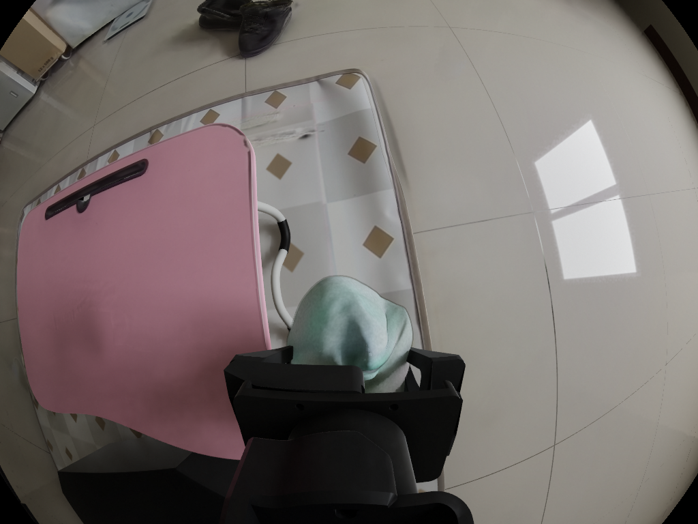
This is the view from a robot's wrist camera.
The black shoe at (270, 25) has a depth from the camera of 55.0 centimetres.
The direct distance between point (150, 150) and the black shoe at (270, 25) works out to 56.0 centimetres.
Point (345, 163) sits 53.1 centimetres from the camera.
In the depth comparison of point (288, 250) and point (150, 150), the closer one is point (150, 150).
The range from the camera to point (197, 329) is 26.1 centimetres.
Checking point (416, 469) against point (59, 350), the farther from the camera turns out to be point (59, 350).
